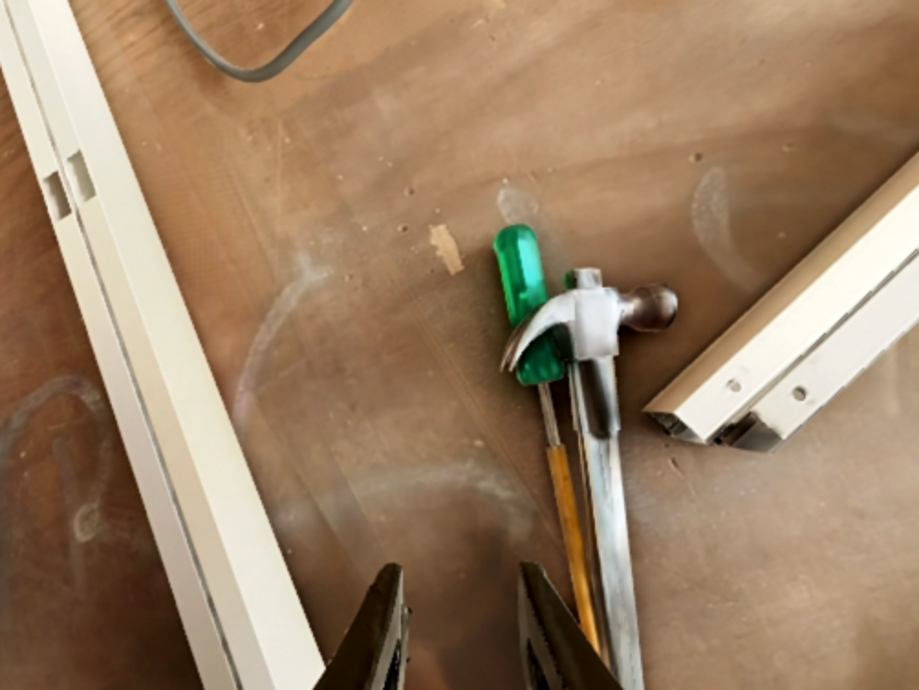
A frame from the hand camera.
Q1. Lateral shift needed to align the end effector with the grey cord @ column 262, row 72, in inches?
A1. left 5.1 inches

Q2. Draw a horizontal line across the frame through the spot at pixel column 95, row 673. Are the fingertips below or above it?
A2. above

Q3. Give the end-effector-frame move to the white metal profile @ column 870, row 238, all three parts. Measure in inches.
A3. right 7.2 inches, up 2.6 inches, forward 4.7 inches

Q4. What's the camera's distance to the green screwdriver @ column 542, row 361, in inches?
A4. 8.1 inches

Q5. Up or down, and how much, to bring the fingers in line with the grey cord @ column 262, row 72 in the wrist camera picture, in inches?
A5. up 6.2 inches

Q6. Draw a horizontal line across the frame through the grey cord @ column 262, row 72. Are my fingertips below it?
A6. yes

